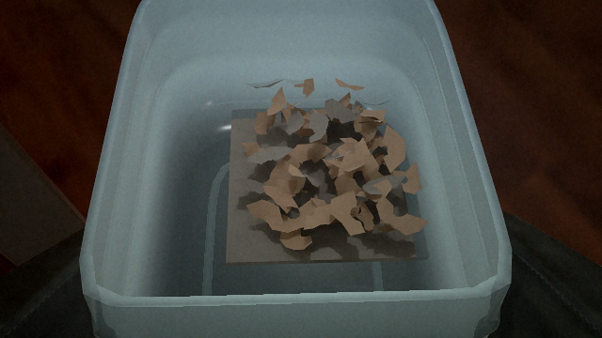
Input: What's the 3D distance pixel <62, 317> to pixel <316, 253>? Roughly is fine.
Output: Somewhere around 2 inches.
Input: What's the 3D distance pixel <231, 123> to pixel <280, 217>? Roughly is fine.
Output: Somewhere around 1 inch.
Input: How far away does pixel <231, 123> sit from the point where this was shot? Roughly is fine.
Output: About 5 inches from the camera.
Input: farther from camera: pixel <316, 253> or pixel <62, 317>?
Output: Pixel <316, 253> is more distant.
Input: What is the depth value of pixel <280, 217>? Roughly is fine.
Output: Somewhere near 4 inches.
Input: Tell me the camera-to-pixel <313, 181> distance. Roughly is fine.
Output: About 5 inches.
